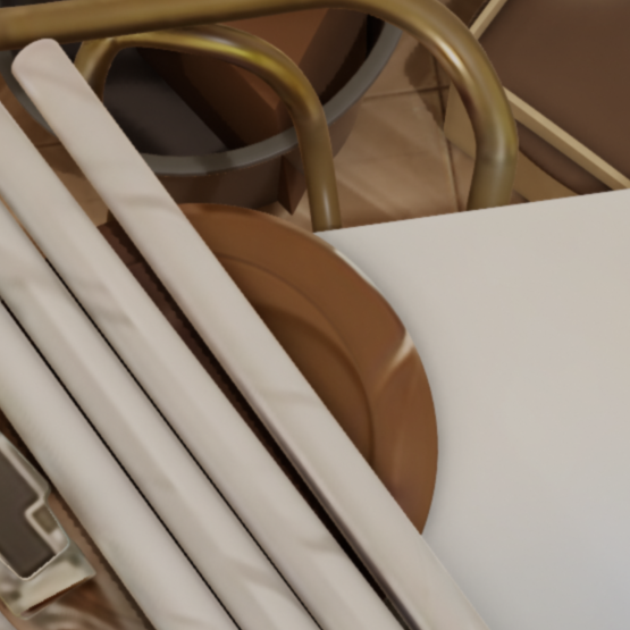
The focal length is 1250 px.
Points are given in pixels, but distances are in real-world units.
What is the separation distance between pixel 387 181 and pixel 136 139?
1.143 ft

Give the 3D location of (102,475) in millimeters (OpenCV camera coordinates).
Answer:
(-127, 96, 744)

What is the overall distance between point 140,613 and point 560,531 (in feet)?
0.867

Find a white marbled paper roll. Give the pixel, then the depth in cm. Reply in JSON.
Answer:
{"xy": [30, 300], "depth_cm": 78.2}

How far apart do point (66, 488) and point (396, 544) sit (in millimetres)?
200

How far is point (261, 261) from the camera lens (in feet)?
2.697

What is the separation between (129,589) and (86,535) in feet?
0.188

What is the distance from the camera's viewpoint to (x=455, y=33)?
914 mm

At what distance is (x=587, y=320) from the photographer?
82.7 cm

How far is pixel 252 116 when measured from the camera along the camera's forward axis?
1.480 meters

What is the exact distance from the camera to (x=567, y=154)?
1478mm

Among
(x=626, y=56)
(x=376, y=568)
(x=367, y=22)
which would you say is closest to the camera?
(x=376, y=568)

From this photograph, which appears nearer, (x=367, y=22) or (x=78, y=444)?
(x=78, y=444)

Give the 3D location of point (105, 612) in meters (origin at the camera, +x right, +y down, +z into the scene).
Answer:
(-0.129, 0.182, 0.759)

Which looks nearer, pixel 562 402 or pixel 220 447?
pixel 220 447

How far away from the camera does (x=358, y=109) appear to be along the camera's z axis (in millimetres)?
1627

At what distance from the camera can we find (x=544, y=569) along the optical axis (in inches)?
30.58

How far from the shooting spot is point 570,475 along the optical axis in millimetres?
795
